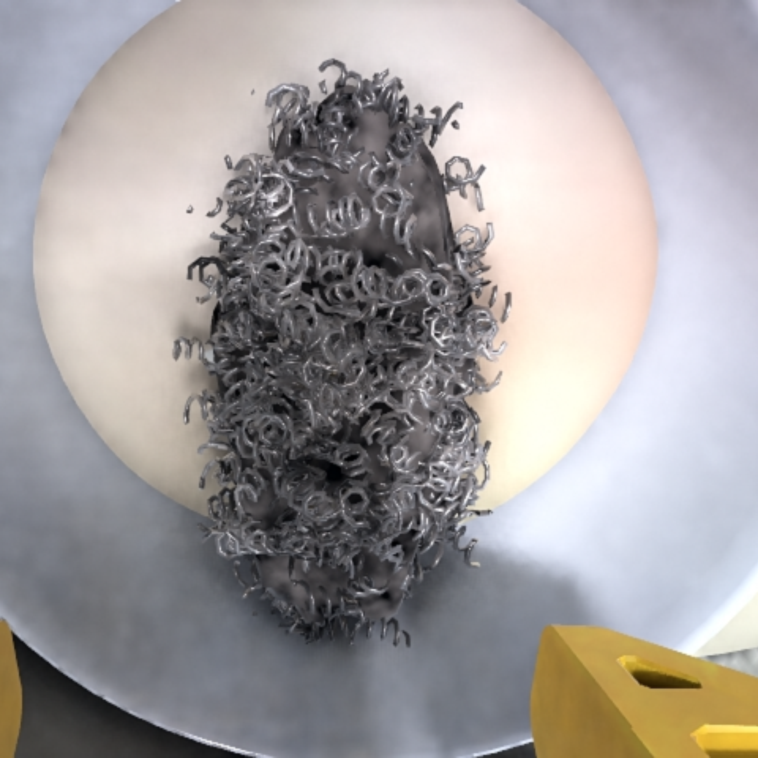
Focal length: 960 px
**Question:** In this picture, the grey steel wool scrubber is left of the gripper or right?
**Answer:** Right

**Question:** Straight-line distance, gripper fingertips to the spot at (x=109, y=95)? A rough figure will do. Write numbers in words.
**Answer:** Ten centimetres

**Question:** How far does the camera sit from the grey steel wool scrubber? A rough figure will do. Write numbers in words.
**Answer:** Fifteen centimetres

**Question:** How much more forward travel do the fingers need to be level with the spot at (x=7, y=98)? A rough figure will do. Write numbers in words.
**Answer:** Seven centimetres

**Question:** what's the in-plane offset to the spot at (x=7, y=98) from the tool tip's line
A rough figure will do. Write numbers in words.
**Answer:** Four centimetres left, then four centimetres up

